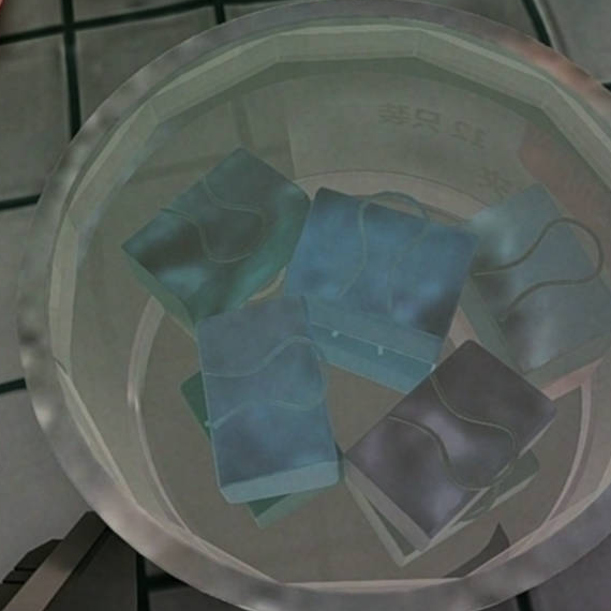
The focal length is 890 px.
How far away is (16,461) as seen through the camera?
18.5cm

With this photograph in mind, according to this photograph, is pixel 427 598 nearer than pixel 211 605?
Yes

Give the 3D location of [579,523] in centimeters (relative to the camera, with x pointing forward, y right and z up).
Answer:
(11.6, 3.6, -2.9)

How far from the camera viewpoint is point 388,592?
0.374 feet

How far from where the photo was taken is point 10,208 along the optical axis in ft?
0.695

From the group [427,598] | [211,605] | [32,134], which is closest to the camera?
[427,598]

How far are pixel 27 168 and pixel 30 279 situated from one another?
90 millimetres

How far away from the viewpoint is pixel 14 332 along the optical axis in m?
0.198

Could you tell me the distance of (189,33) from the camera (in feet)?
0.748

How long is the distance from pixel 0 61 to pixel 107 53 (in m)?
0.027

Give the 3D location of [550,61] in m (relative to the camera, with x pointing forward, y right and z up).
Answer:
(0.146, 0.040, 0.040)

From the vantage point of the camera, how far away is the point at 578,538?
11.5 cm

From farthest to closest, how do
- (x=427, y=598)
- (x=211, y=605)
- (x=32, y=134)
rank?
(x=32, y=134) → (x=211, y=605) → (x=427, y=598)

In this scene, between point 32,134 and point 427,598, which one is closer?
point 427,598

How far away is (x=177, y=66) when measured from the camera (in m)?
0.149

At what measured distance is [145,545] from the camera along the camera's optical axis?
0.386 ft

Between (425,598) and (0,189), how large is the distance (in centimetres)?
14.8

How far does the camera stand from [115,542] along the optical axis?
0.136m

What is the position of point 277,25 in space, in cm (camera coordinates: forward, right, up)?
(15.1, -0.5, 4.7)

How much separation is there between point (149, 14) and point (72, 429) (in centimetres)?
14.1

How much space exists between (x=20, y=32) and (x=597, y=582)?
0.188m

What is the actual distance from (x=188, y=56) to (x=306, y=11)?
2.1 cm
